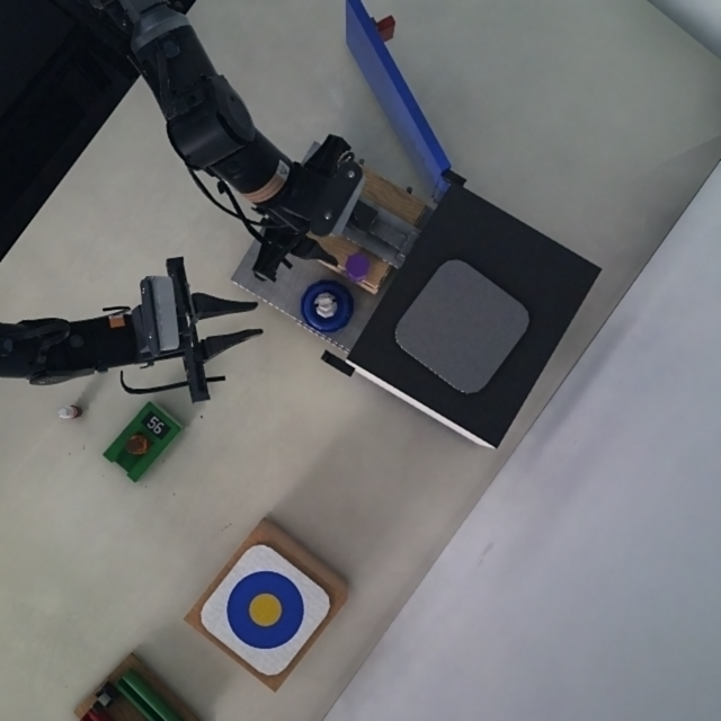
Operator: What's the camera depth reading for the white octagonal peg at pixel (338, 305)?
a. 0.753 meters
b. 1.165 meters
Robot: b.
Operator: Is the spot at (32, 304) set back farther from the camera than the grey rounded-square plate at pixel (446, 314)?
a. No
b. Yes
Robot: b.
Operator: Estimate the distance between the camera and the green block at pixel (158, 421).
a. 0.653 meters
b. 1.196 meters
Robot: b.
